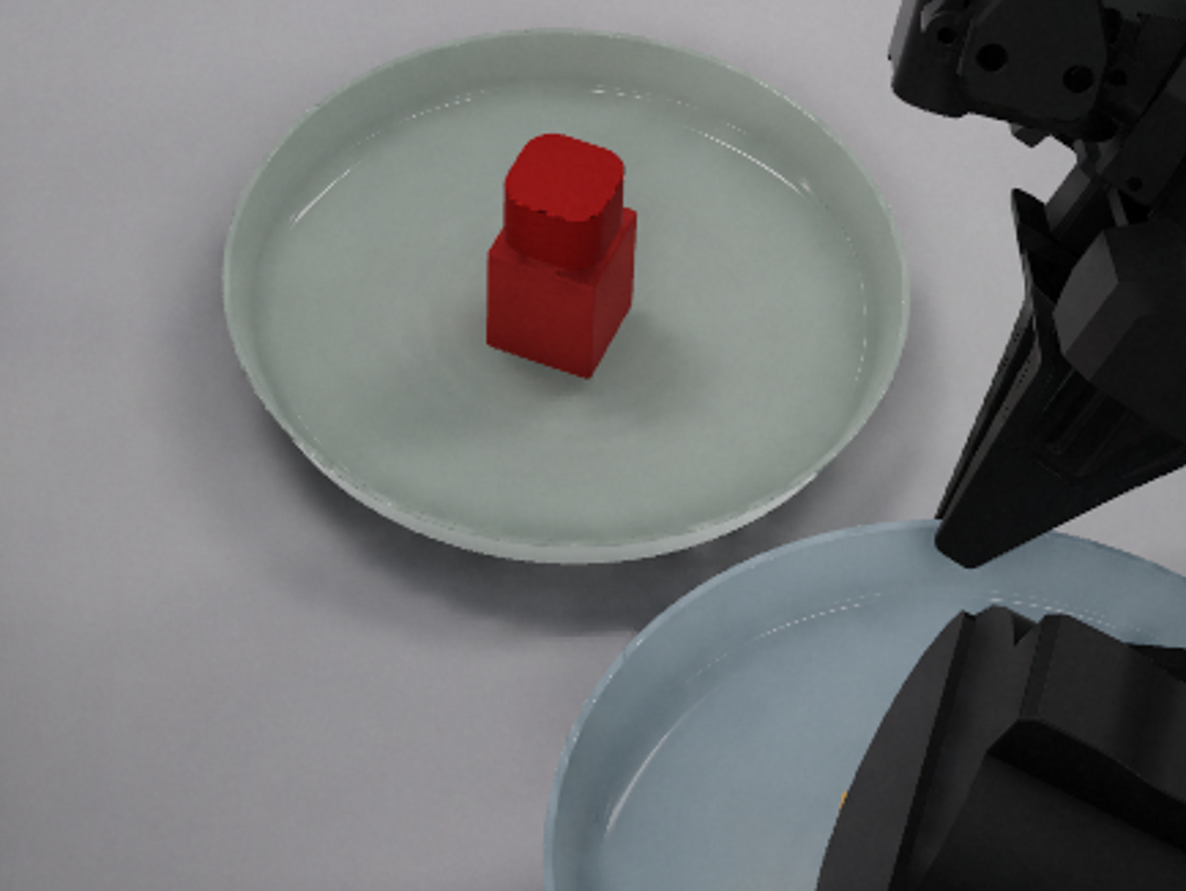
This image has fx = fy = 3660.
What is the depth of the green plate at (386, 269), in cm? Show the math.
Actual size ≈ 18.1 cm
Edges: (224, 295), (909, 295)
Apparent size = 909 - 224 = 685 px
Depth = focal length × actual size / apparent size = 3660 × 18.1 / 685 = 96.7 cm
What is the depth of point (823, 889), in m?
0.540
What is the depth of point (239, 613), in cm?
91.4
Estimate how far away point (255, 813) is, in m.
0.874
